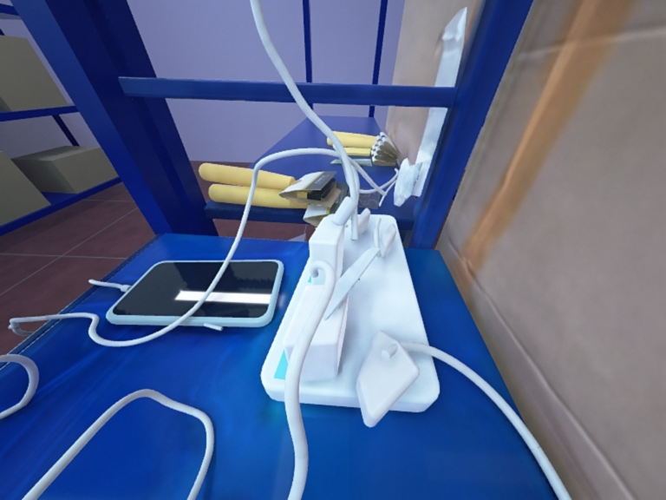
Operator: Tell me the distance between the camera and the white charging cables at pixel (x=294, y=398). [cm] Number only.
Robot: 5.4
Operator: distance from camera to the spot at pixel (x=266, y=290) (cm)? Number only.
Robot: 21.1
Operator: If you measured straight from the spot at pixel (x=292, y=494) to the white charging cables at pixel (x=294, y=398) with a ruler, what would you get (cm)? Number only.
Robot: 3.4
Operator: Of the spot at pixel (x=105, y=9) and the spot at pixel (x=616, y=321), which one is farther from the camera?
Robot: spot at pixel (x=105, y=9)
